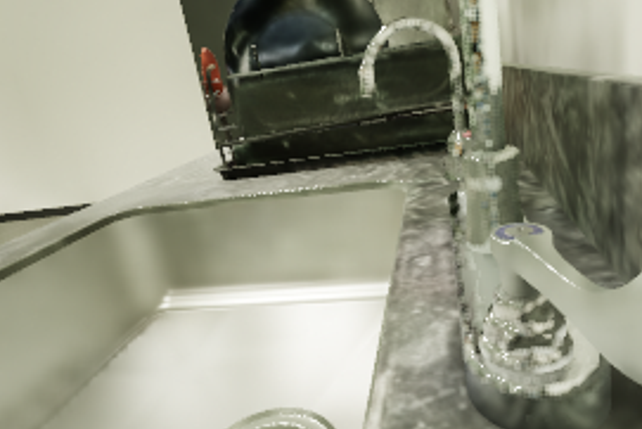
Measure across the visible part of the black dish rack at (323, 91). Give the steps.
Actual size ≈ 14.8 cm
Opposite edges: (323, 59), (336, 168)
Size in the image = √((336 - 323)² + (168 - 59)²) = 110 px
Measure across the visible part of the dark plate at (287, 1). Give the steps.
Actual size ≈ 19.7 cm
Opposite edges: (225, 27), (369, 2)
Size in the image = √((369 - 225)² + (27 - 2)²) = 146 px
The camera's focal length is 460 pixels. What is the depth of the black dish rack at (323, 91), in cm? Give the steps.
Depth = focal length × actual size / size in the image = 460 × 14.8 / 110 = 61.9 cm
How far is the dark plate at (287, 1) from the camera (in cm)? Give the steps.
Depth = focal length × actual size / size in the image = 460 × 19.7 / 146 = 62.1 cm
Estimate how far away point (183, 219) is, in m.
0.61
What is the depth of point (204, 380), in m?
0.47
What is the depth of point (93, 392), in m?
0.47
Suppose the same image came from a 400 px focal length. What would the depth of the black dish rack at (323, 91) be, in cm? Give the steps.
Depth = focal length × actual size / size in the image = 400 × 14.8 / 110 = 53.8 cm
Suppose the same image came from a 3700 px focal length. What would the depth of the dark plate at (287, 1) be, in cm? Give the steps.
Depth = focal length × actual size / size in the image = 3700 × 19.7 / 146 = 499.2 cm
